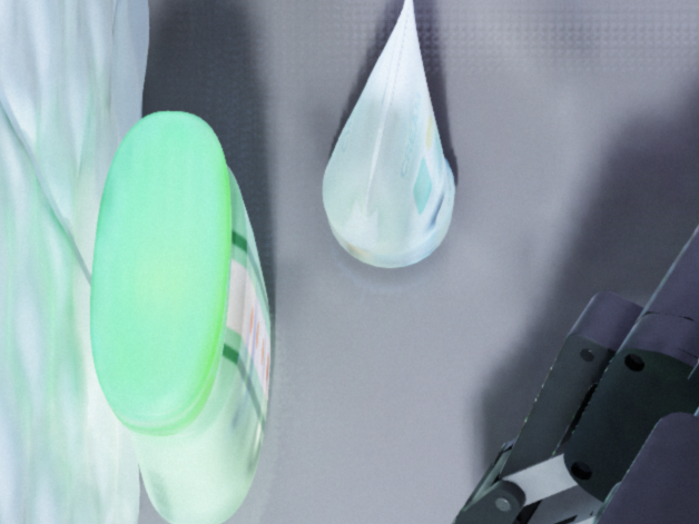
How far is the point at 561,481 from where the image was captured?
0.677 m

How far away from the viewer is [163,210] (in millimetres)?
692

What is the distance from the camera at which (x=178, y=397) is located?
2.236 ft

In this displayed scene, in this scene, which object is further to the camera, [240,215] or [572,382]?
[240,215]

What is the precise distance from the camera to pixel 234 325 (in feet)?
2.347

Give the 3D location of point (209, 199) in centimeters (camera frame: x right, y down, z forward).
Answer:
(-3.1, -1.4, 69.2)

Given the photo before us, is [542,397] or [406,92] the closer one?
[542,397]

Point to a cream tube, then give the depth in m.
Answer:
[378,215], 0.757 m

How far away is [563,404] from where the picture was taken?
2.183 feet

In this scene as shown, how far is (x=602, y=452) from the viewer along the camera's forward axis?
64.2 cm

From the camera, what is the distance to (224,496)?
2.555 feet

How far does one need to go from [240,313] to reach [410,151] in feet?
0.240

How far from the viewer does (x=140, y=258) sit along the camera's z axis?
27.13 inches

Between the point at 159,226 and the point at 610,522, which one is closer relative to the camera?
the point at 610,522

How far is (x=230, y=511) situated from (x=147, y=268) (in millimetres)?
127

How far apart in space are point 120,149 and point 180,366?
0.052 meters

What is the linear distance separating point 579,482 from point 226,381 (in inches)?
3.93

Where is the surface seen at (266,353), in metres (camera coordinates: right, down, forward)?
(-0.021, 0.023, 0.796)
